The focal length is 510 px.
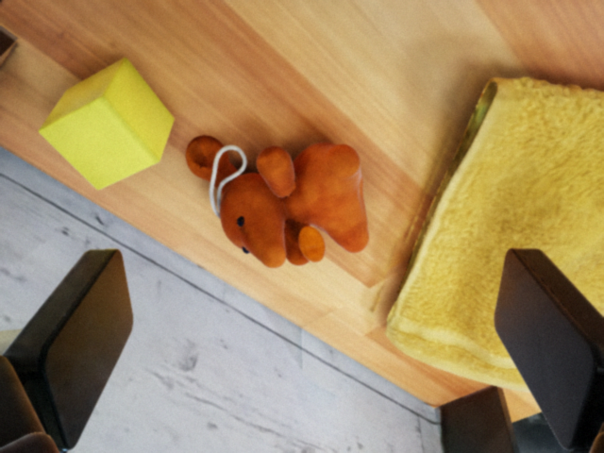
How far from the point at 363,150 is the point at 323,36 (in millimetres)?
52

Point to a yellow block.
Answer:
[91,117]

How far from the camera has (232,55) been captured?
183 mm

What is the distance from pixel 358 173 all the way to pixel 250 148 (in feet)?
0.158

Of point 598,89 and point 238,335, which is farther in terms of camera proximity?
point 238,335

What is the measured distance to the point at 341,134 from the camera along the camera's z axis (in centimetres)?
20.6

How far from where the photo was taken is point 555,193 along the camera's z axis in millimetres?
200

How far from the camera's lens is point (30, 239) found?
199mm

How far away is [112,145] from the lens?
0.174m

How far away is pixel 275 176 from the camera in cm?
18.4

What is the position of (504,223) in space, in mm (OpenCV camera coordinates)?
(86, -1, 216)

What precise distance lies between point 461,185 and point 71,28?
157 millimetres

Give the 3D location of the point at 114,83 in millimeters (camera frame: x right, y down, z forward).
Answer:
(-63, -48, 170)

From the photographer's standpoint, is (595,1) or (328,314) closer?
(595,1)

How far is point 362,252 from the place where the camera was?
0.832 feet

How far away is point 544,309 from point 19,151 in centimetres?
20.7

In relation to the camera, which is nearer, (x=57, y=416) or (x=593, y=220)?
(x=57, y=416)

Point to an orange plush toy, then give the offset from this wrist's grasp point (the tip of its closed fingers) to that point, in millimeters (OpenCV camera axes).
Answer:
(316, 178), offset (3, -24, 61)

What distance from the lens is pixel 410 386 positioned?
13.51 inches
